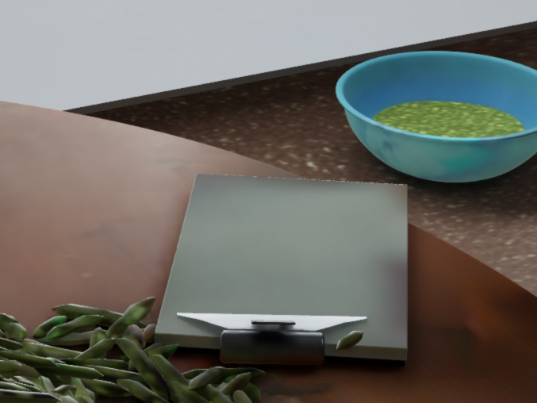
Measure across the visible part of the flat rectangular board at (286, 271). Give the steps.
Real span ≈ 14.2 cm
Edge pixels: (172, 266), (407, 278)
Span in the image = √((407 − 172)² + (278 − 266)²) = 235 px
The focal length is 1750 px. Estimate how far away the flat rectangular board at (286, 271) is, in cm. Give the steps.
Distance = focal length × real span / span in the image = 1750 × 14.2 / 235 = 105.7 cm
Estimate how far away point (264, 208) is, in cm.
112.9
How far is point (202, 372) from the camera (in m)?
0.957
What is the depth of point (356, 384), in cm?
96.4
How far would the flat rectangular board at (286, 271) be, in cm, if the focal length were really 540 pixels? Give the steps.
Distance = focal length × real span / span in the image = 540 × 14.2 / 235 = 32.6 cm
